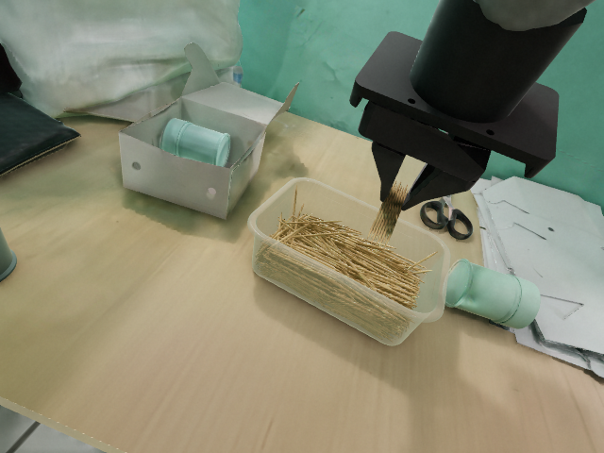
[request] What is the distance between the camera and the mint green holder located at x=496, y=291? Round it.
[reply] 30 cm
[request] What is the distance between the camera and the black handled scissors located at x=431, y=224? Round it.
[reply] 43 cm
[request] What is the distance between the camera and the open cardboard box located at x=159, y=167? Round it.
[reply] 32 cm
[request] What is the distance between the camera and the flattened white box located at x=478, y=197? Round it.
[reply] 54 cm
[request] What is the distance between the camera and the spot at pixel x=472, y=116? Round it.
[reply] 16 cm
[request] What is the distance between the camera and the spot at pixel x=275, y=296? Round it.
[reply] 29 cm
